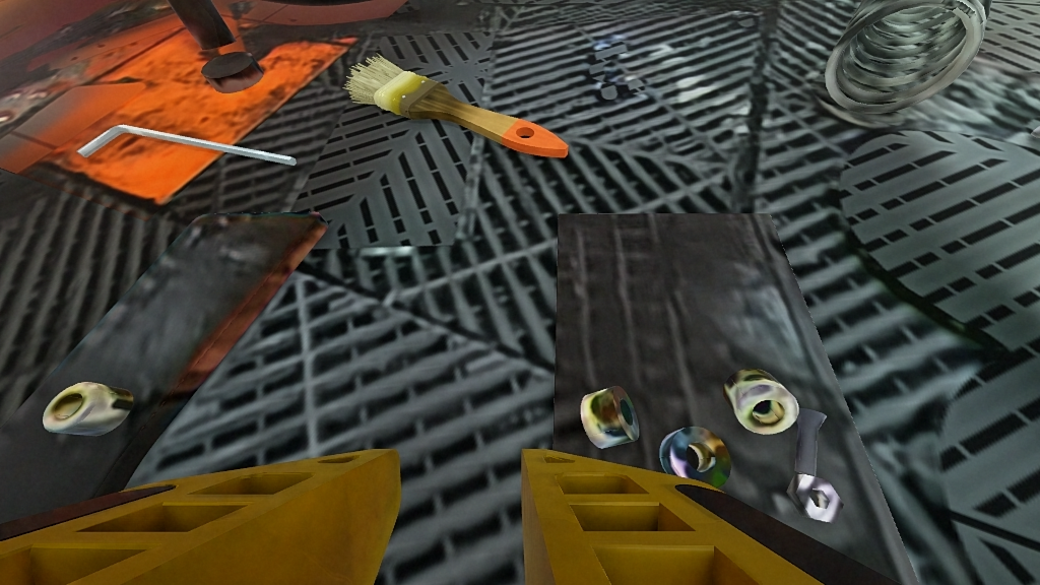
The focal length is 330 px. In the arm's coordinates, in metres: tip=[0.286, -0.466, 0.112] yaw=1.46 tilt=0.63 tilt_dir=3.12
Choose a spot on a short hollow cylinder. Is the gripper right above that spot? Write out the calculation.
Short hollow cylinder: pixel (599, 413)
Where the gripper would land: (493, 476)
Gap right in the picture: about 0.037 m
Gap up in the picture: about 0.017 m
Picture right, in the arm's axes = (cos(yaw), sin(yaw)) = (cos(1.46), sin(1.46)) = (0.111, 0.994)
Picture up, in the arm's axes = (-sin(yaw), cos(yaw)) = (-0.994, 0.111)
Move = gap right * picture right + gap up * picture up = 0.037 * (0.111, 0.994) + 0.017 * (-0.994, 0.111) = (-0.013, 0.039) m
Target = tip + move = (0.286, -0.466) + (-0.013, 0.039) = (0.273, -0.427) m
Length of the move = sqrt((-0.013)^2 + 0.039^2) = 0.041 m
Lined up (within 0.02 m)? 0.041 >= 0.02, so no
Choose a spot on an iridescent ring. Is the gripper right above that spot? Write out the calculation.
Iridescent ring: pixel (671, 449)
Where the gripper would land: (493, 476)
Gap right in the picture: about 0.060 m
Gap up in the picture: about 0.007 m
Picture right, in the arm's axes = (cos(yaw), sin(yaw)) = (cos(1.46), sin(1.46)) = (0.111, 0.994)
Picture up, in the arm's axes = (-sin(yaw), cos(yaw)) = (-0.994, 0.111)
Move = gap right * picture right + gap up * picture up = 0.060 * (0.111, 0.994) + 0.007 * (-0.994, 0.111) = (0.000, 0.060) m
Target = tip + move = (0.286, -0.466) + (0.000, 0.060) = (0.286, -0.406) m
Length of the move = sqrt(0.000^2 + 0.060^2) = 0.060 m
Lined up (within 0.02 m)? 0.060 >= 0.02, so no
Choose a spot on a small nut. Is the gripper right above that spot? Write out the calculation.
Small nut: pixel (829, 508)
Where the gripper would land: (493, 476)
Gap right in the picture: about 0.106 m
Gap up in the picture: about -0.009 m
Picture right, in the arm's axes = (cos(yaw), sin(yaw)) = (cos(1.46), sin(1.46)) = (0.111, 0.994)
Picture up, in the arm's axes = (-sin(yaw), cos(yaw)) = (-0.994, 0.111)
Move = gap right * picture right + gap up * picture up = 0.106 * (0.111, 0.994) + (-0.009) * (-0.994, 0.111) = (0.021, 0.104) m
Target = tip + move = (0.286, -0.466) + (0.021, 0.104) = (0.307, -0.362) m
Length of the move = sqrt(0.021^2 + 0.104^2) = 0.106 m
Lined up (within 0.02 m)? 0.106 >= 0.02, so no
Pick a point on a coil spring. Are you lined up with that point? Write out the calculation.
Coil spring: pixel (871, 13)
Where the gripper would land: (493, 476)
Gap right in the picture: about 0.199 m
Gap up in the picture: about 0.212 m
Picture right, in the arm's axes = (cos(yaw), sin(yaw)) = (cos(1.46), sin(1.46)) = (0.111, 0.994)
Picture up, in the arm's axes = (-sin(yaw), cos(yaw)) = (-0.994, 0.111)
Move = gap right * picture right + gap up * picture up = 0.199 * (0.111, 0.994) + 0.212 * (-0.994, 0.111) = (-0.189, 0.221) m
Target = tip + move = (0.286, -0.466) + (-0.189, 0.221) = (0.097, -0.245) m
Length of the move = sqrt((-0.189)^2 + 0.221^2) = 0.291 m
Lined up (within 0.02 m)? 0.291 >= 0.02, so no
